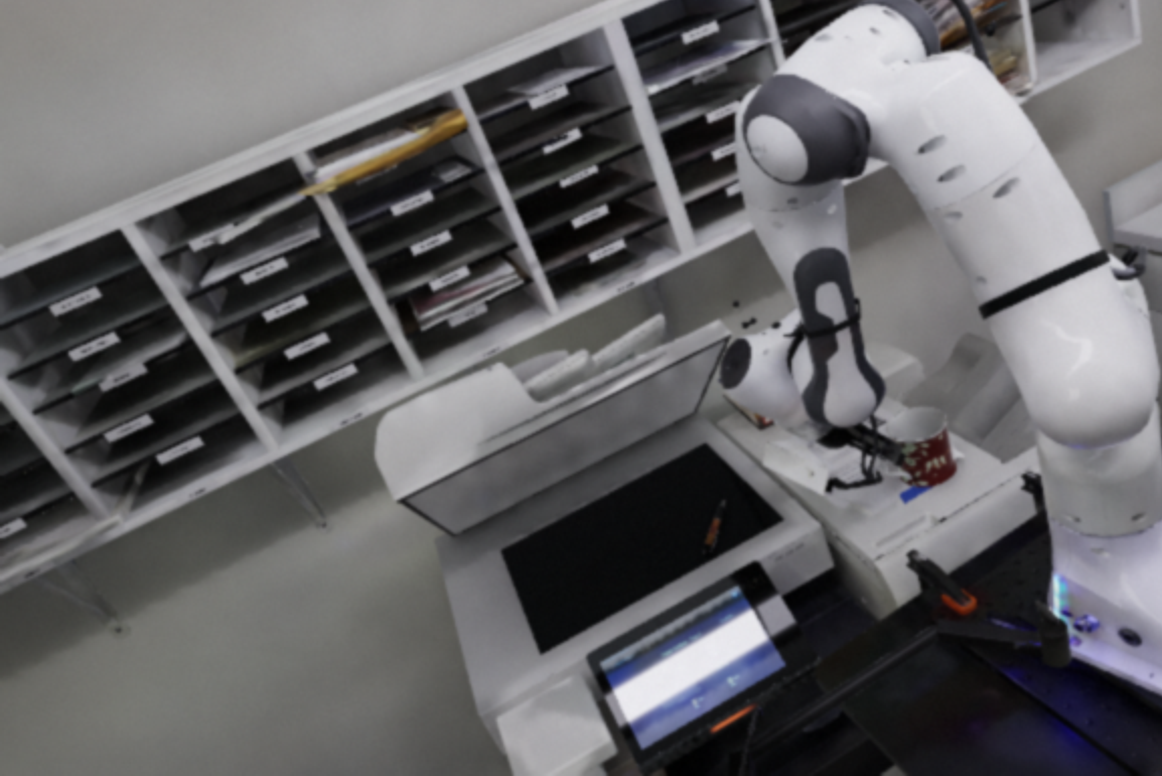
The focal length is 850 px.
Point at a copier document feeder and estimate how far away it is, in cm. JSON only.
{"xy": [540, 440], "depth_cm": 128.9}
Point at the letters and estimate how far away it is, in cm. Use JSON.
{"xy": [341, 160], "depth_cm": 120.7}
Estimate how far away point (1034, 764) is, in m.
0.850
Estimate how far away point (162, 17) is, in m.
1.348
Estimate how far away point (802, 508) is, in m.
1.374
